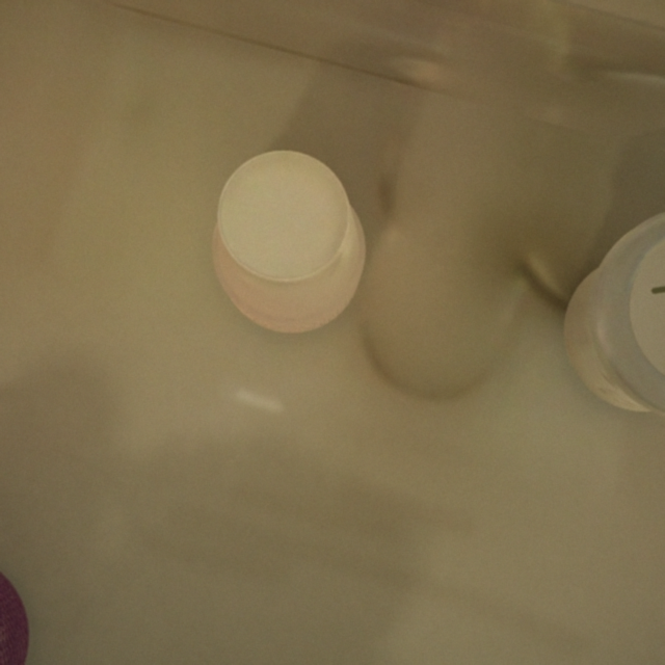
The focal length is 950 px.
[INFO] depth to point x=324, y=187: 36.2 cm
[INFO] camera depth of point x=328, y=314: 43.5 cm
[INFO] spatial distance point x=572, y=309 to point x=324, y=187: 16.0 cm
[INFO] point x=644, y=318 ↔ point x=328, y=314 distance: 13.8 cm
